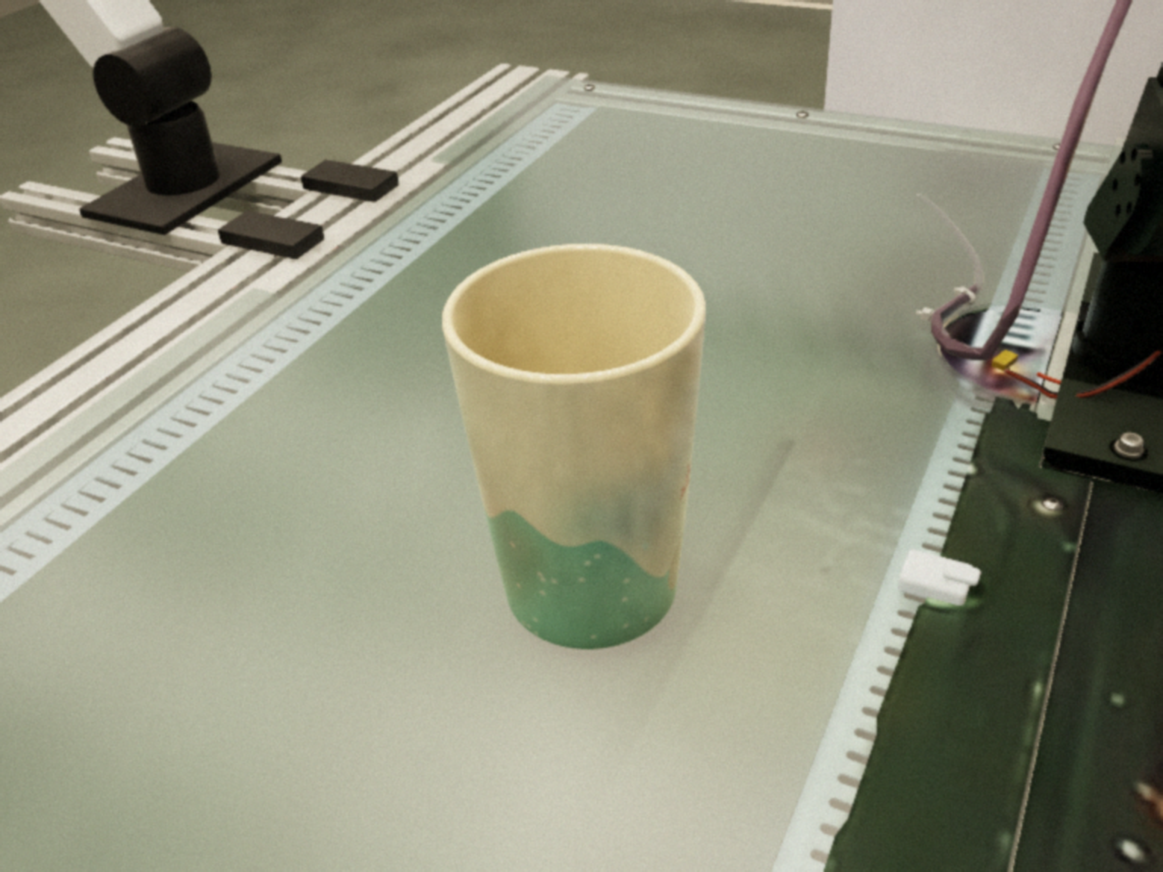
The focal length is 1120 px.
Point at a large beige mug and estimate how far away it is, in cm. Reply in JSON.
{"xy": [583, 533], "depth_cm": 40.0}
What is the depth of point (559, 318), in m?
0.441
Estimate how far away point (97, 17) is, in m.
0.742
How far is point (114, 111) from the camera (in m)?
0.775
